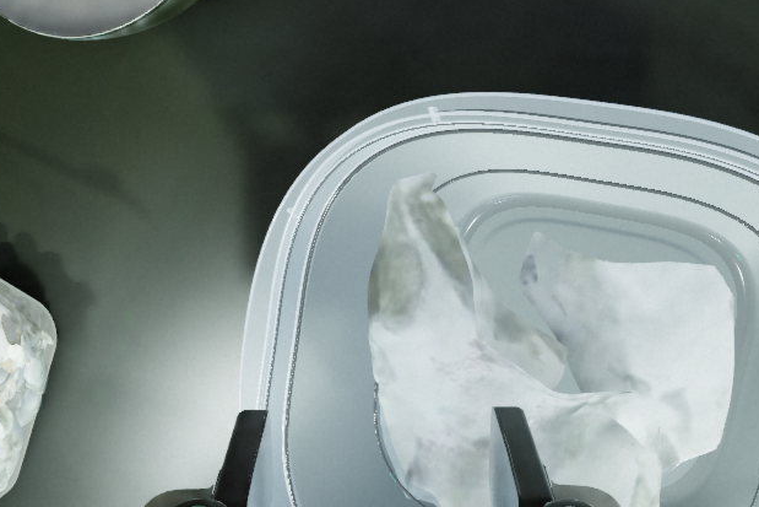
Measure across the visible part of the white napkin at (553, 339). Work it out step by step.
Actual size ≈ 11.4 cm
Opposite edges: (368, 339), (734, 339)
Apparent size = 734 − 368 = 366 px
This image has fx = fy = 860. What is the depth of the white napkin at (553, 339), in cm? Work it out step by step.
Distance = focal length × actual size / apparent size = 860 × 11.4 / 366 = 26.8 cm
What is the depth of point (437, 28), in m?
0.31
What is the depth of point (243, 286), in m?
0.34
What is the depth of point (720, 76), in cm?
27.5
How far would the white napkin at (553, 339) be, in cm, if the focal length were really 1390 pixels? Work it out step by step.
Distance = focal length × actual size / apparent size = 1390 × 11.4 / 366 = 43.3 cm
